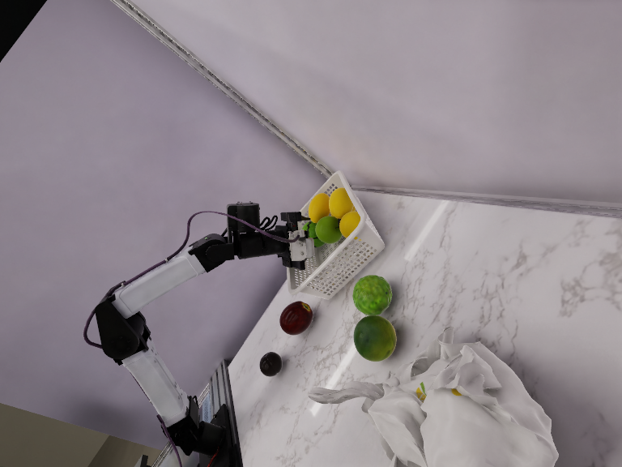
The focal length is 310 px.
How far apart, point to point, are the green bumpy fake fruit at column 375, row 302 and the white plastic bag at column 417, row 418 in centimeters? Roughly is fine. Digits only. 26
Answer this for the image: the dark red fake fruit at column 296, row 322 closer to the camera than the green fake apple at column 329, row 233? Yes
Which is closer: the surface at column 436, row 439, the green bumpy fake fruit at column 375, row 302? surface at column 436, row 439
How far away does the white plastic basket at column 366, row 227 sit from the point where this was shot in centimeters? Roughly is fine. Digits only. 66
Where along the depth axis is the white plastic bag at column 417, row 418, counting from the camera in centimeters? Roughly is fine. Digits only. 30
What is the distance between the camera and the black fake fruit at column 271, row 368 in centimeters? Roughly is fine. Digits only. 73
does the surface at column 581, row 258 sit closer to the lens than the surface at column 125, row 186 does Yes
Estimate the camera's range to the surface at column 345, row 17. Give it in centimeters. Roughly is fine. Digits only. 40
